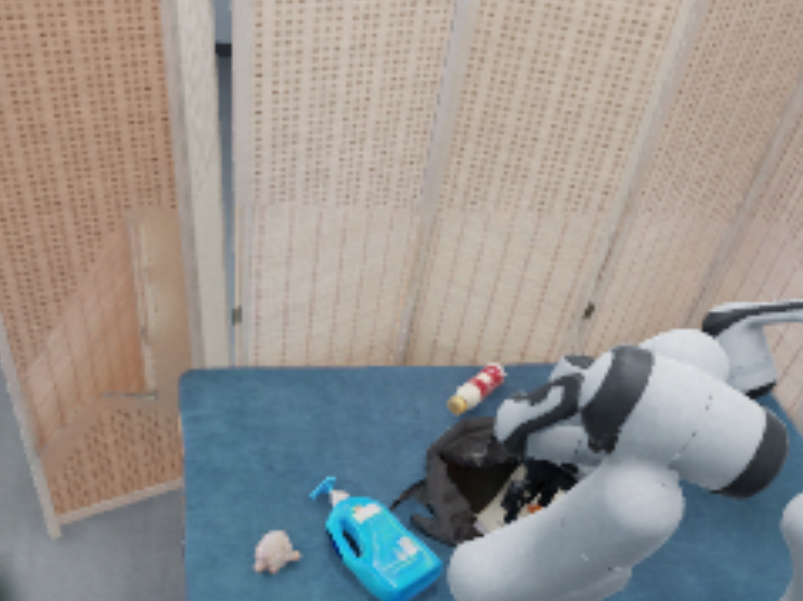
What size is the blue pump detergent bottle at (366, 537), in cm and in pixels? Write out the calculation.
Actual span ≈ 22.5 cm
Opposite edges: (335, 506), (419, 590)
Span in the image = √((419 − 335)² + (590 − 506)²) = 119 px
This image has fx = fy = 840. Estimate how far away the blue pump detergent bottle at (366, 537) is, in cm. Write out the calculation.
Distance from the camera = focal length × actual span / span in the image = 840 × 22.5 / 119 = 158.8 cm
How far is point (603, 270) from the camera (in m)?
1.909
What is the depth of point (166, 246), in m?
1.990
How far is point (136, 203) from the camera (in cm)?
188.3
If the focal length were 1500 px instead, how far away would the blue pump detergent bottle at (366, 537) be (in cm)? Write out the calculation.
Distance from the camera = focal length × actual span / span in the image = 1500 × 22.5 / 119 = 283.6 cm
